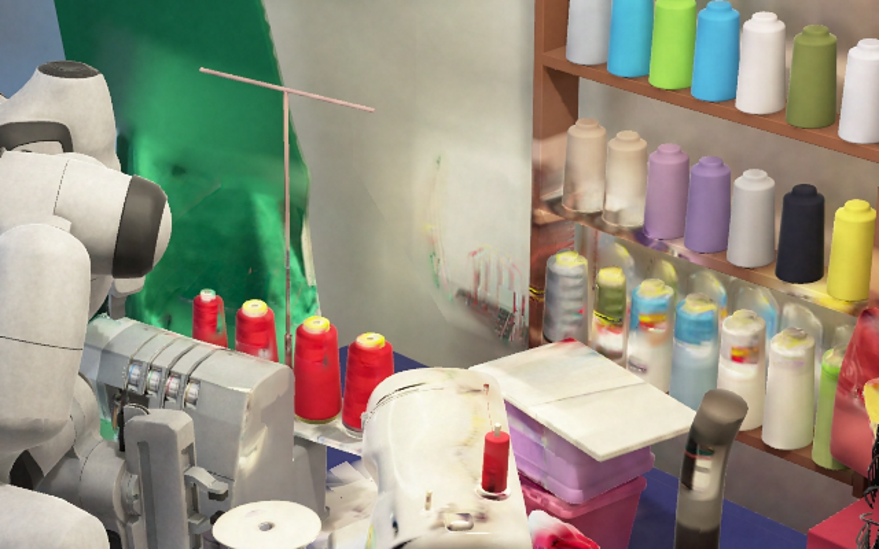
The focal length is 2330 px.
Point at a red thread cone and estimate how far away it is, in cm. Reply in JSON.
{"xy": [313, 353], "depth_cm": 276.9}
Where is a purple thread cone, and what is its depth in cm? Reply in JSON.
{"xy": [703, 180], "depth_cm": 282.6}
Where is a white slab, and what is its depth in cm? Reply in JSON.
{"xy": [556, 382], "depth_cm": 278.1}
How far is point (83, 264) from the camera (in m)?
2.193
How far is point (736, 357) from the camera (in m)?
2.864
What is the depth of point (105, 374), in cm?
274.1
